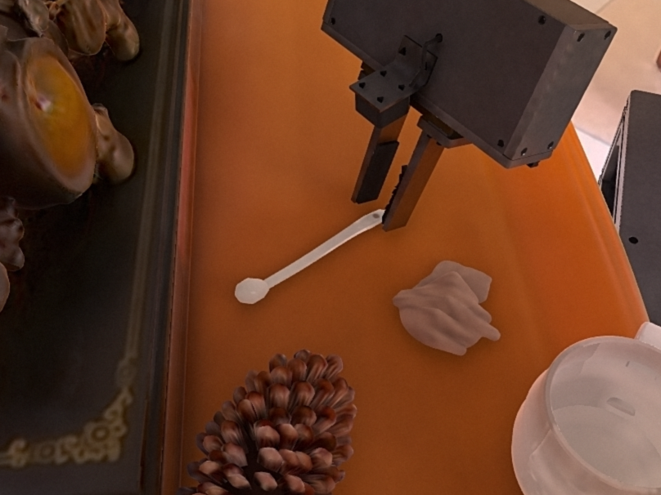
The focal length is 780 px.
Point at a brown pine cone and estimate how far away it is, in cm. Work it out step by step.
Pixel: (252, 480)
Endpoints: (199, 433), (336, 482)
Apparent size = sqrt((336 - 199)**2 + (482 - 433)**2) = 145 px
Physical size ~ 6.7 cm
Depth = focal length * physical size / apparent size = 780 * 6.7 / 145 = 36.0 cm
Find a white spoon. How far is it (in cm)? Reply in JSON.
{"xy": [249, 292], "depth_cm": 47.0}
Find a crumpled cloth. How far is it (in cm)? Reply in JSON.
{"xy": [450, 301], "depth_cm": 45.9}
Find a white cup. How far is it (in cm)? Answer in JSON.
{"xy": [579, 461], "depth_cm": 33.3}
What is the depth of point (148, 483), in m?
0.34
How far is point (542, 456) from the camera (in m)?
0.35
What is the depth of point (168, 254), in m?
0.43
